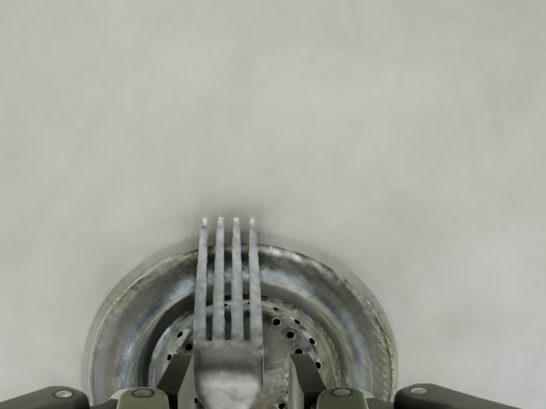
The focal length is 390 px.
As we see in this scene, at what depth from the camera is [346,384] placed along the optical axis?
5.62 inches

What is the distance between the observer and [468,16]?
137mm

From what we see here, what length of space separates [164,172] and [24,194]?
0.178ft

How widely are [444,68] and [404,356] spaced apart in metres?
0.112

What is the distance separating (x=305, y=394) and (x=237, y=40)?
116mm

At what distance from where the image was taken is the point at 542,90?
0.462ft

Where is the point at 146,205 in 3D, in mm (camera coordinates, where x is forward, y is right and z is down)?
(126, -43, 0)

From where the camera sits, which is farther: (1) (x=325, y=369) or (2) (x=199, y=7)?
(1) (x=325, y=369)

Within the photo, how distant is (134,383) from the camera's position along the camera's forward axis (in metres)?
0.131

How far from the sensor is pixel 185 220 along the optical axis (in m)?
0.127

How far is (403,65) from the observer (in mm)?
134

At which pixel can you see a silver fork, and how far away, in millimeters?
(237, 358), 136 millimeters

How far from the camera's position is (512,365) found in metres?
0.135

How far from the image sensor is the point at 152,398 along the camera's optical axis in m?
0.079

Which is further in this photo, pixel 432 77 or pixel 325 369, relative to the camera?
pixel 325 369

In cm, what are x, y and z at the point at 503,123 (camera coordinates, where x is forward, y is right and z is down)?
(13.8, 9.6, -3.2)

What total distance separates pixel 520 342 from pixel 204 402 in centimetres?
13.2
